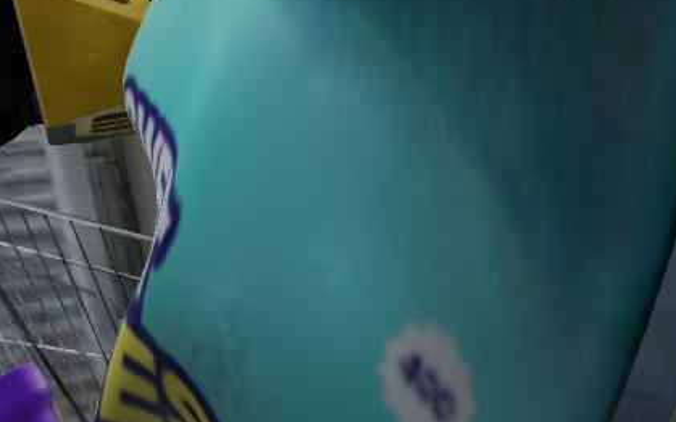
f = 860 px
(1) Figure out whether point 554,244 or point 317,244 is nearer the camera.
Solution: point 554,244
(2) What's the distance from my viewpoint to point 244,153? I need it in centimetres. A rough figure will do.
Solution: 11 centimetres
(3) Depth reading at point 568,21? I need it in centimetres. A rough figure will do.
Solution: 6 centimetres
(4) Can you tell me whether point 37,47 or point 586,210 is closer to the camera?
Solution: point 586,210
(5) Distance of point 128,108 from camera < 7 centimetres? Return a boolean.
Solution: false
